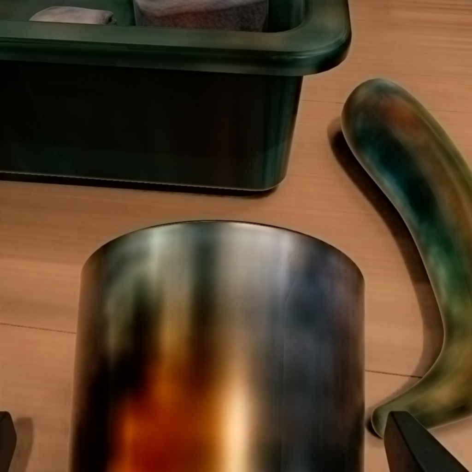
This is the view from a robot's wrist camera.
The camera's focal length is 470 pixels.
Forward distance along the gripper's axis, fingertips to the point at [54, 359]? 4.4 centimeters along the approach axis.
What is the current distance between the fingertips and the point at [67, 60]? It measures 11.0 centimeters.
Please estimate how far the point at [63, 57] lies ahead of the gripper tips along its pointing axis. That'd be 7.0 centimeters.
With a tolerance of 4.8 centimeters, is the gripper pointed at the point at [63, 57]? No
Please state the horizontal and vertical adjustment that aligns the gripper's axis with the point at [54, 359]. The gripper should go 5.2 centimeters to the left and 1.8 centimeters down.
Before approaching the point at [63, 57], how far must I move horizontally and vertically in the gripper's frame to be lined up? The alignment correction needed for the point at [63, 57] in the gripper's own frame is 4.3 centimeters to the left and 7.4 centimeters up.
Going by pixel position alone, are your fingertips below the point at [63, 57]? Yes.
